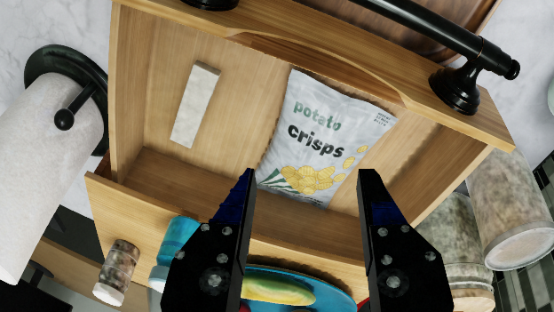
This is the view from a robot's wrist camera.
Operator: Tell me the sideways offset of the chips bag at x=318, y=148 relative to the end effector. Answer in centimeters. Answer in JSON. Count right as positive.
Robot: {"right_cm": 0.8}
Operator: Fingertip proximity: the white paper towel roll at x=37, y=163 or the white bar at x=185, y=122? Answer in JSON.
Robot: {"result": "white bar"}
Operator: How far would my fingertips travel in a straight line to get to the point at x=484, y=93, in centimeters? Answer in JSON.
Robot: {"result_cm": 26.2}
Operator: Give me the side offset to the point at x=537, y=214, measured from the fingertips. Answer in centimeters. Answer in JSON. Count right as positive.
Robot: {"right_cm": 27.0}
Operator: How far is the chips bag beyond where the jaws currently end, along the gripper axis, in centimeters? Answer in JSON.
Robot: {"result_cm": 17.3}
